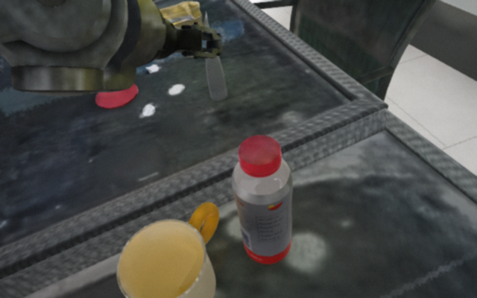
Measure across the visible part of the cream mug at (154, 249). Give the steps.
Actual span ≈ 9.0 cm
Edges: (122, 249), (205, 249)
Span in the image = 205 - 122 = 83 px
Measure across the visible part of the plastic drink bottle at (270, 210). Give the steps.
Actual span ≈ 5.5 cm
Edges: (238, 214), (291, 209)
Span in the image = sqrt((291 - 238)^2 + (214 - 209)^2) = 53 px
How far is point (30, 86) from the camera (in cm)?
20.3
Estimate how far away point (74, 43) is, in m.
0.19
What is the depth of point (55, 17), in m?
0.18
